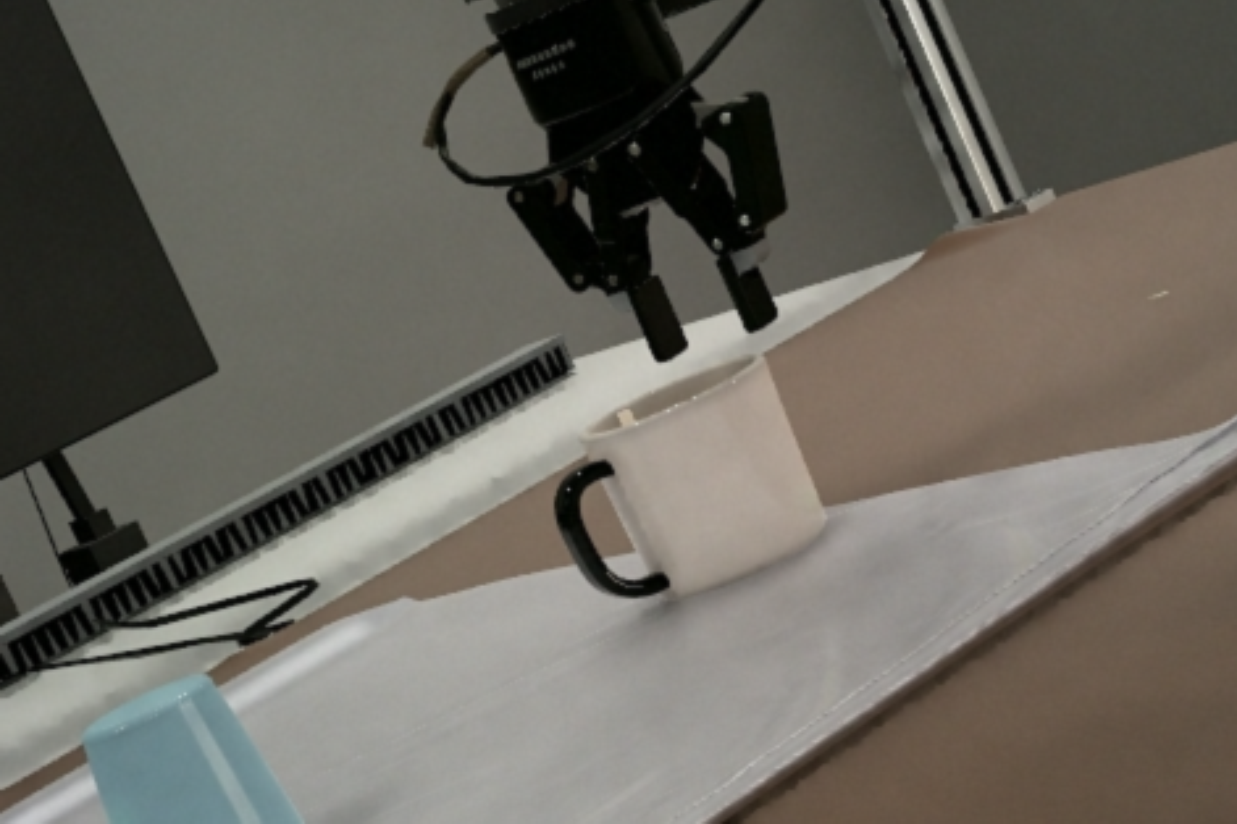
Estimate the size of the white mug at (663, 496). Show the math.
Physical span ≈ 11.9 cm
Endpoints: (562, 536), (797, 444)
Span in pixels = √((797 − 562)² + (536 − 444)²) = 252 px
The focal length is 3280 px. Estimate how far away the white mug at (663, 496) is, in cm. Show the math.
Distance = focal length × physical span ÷ span in pixels = 3280 × 11.9 ÷ 252 = 154.9 cm
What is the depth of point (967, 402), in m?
1.755
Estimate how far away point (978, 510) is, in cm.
144.2
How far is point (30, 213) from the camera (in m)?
2.614
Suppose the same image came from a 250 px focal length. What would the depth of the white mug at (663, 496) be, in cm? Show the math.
Distance = focal length × physical span ÷ span in pixels = 250 × 11.9 ÷ 252 = 11.8 cm
